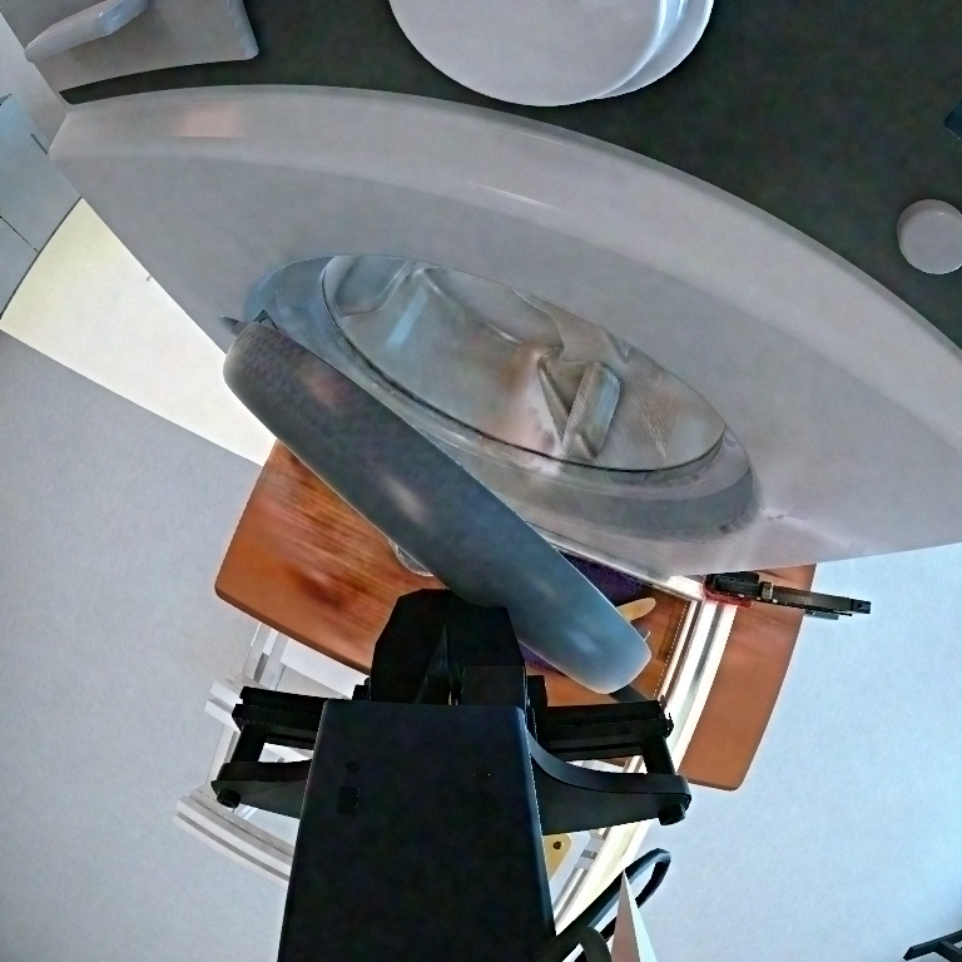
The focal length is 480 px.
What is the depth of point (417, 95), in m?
0.081
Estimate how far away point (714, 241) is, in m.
0.081
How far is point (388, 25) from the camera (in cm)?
6.1
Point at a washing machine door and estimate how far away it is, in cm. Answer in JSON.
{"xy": [266, 363], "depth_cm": 13.1}
